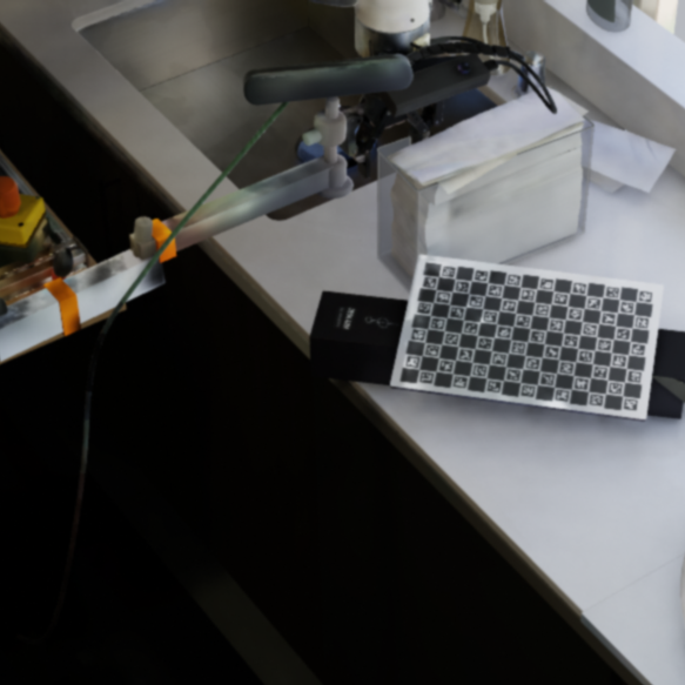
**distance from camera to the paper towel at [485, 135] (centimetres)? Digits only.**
247

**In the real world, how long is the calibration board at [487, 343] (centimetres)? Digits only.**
30

